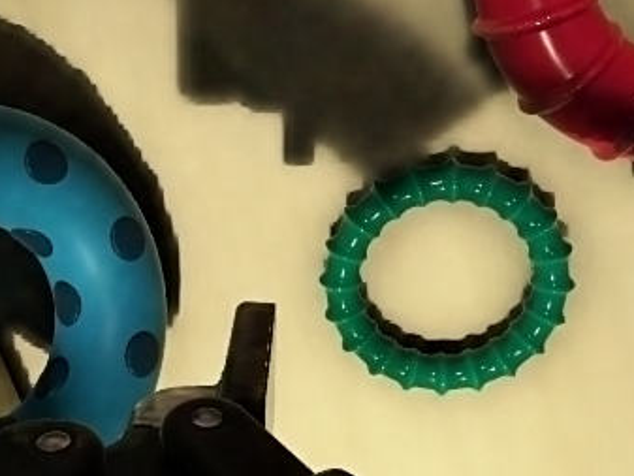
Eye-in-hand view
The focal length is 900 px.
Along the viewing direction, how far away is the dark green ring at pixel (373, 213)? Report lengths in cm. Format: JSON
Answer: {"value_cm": 21.7}
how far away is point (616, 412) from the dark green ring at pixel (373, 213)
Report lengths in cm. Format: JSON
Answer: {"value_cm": 9.3}
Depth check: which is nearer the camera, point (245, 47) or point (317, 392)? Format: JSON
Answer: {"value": "point (245, 47)"}
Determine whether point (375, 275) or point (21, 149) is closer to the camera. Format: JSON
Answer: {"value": "point (21, 149)"}
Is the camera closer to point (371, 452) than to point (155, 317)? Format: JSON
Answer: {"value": false}
